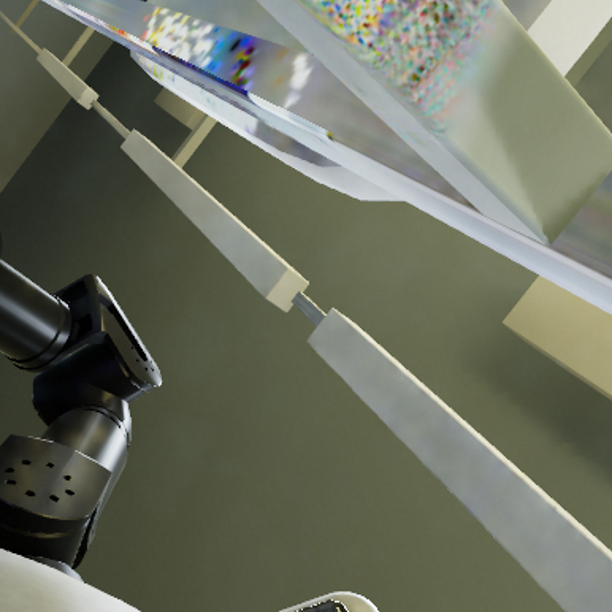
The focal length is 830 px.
What's the range from the camera to the spot at column 539, row 178?
25.8 cm
Not the pixel distance, the real one: how far is the spot at column 357, row 183 from the spot at column 67, row 527?
31.0 cm
From the spot at column 539, row 178, how far is the spot at column 590, row 7?
25.6 cm
Which is farther from the spot the photo was taken from, the spot at column 333, row 327 or the spot at column 67, row 527?
the spot at column 333, row 327
Which is the closer of the two, the spot at column 357, row 183 or the spot at column 590, row 7?
the spot at column 590, row 7
If I'm looking through this camera, how far away is the spot at column 283, row 7?
22.2 cm
Give the depth of the spot at column 263, row 248 relative to the camera.
158.4 cm
